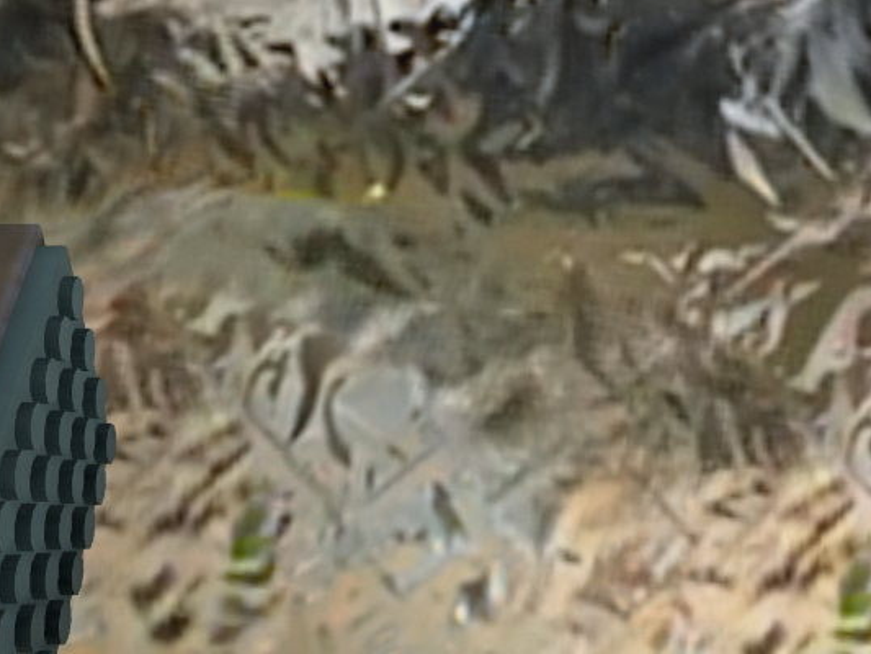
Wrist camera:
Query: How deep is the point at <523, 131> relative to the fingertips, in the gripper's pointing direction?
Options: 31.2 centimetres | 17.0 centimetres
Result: 17.0 centimetres
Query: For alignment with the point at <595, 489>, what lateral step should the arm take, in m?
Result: right by 0.019 metres
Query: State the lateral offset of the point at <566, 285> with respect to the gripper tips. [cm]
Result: right by 1.3 centimetres
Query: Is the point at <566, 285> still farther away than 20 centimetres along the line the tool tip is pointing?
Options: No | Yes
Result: No
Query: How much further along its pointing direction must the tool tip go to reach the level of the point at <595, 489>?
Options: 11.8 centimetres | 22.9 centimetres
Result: 11.8 centimetres
